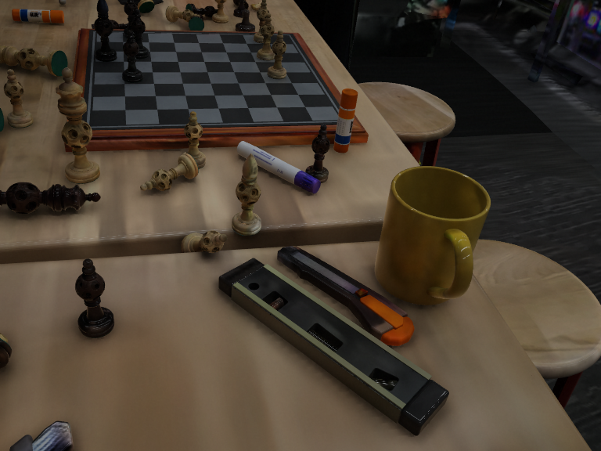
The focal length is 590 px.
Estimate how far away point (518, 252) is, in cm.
115.1
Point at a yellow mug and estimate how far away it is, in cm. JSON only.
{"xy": [422, 225], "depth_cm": 48.7}
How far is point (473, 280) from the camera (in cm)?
57.9
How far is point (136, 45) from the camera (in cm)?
79.3
